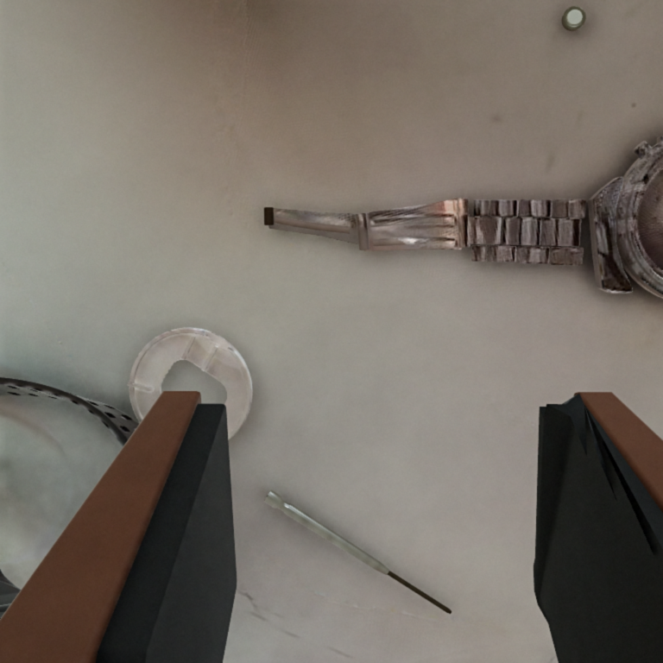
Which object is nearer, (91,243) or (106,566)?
(106,566)

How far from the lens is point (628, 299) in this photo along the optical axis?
20.2 centimetres

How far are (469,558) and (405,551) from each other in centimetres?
2.0

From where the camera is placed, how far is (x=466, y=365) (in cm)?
21.0

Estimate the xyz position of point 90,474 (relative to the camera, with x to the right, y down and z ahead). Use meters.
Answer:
(-0.082, 0.048, 0.230)

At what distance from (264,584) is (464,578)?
6.6 cm

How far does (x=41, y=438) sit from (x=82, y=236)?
0.071m

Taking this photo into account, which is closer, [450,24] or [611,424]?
[611,424]

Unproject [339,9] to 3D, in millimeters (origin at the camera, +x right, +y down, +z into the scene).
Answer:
(2, -97, 203)

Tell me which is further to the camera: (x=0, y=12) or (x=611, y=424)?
(x=0, y=12)

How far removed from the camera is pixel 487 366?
8.25 inches

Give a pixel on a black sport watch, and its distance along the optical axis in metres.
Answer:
[10,387], 0.216 metres

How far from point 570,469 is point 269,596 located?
0.589 ft

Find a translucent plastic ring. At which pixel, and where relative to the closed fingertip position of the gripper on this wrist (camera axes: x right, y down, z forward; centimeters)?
(212, 361), offset (-4.4, -1.0, 13.9)

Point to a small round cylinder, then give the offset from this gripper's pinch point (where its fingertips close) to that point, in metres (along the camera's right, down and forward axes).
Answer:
[571, 18], offset (0.062, -0.108, 0.113)

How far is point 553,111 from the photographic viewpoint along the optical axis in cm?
19.9

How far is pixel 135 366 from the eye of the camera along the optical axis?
22.0 cm

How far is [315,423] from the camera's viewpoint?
0.219 meters

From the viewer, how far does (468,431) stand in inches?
8.37

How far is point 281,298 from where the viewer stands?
215mm
